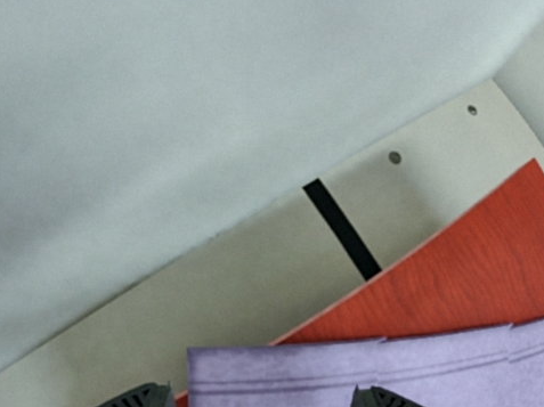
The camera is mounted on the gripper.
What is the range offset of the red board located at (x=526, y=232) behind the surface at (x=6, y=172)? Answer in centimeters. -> 10.2
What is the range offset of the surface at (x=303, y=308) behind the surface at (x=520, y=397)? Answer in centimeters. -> 11.2
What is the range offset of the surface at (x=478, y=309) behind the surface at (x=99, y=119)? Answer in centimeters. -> 6.9
